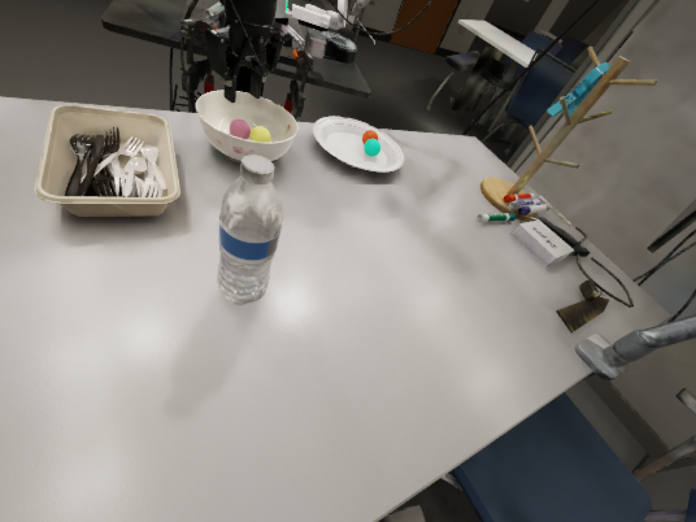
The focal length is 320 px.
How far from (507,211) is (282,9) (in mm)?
764

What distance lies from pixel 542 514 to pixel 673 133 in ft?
4.236

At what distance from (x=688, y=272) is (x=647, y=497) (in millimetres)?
804

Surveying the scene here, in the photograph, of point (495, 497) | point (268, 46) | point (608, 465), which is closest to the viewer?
point (268, 46)

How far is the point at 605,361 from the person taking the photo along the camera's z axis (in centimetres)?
56.2

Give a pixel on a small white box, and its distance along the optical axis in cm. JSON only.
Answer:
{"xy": [530, 233], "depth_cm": 74.5}

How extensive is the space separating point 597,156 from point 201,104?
1.463 metres

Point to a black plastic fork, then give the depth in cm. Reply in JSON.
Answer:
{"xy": [112, 146], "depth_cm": 51.6}

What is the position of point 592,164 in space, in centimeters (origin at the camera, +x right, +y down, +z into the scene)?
(99.3, -38.7, 134.0)

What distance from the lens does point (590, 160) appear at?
4.416 feet

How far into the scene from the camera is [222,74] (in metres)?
0.525

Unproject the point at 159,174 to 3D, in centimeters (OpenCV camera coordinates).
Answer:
(-29.3, -13.2, 50.9)

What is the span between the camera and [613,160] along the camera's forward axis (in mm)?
1281

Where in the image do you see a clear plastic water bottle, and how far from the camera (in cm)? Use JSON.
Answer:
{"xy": [236, 278], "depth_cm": 37.3}

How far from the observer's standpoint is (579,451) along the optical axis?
2.575 ft

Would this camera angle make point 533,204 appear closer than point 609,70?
No

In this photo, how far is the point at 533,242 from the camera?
741 millimetres

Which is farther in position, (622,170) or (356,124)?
(622,170)

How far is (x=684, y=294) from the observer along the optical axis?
114.8cm

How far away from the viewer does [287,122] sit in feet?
2.168

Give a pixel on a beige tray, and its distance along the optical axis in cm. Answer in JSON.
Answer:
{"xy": [62, 124], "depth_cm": 49.1}

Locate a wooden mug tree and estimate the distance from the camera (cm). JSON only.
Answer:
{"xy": [490, 186], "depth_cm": 88.3}
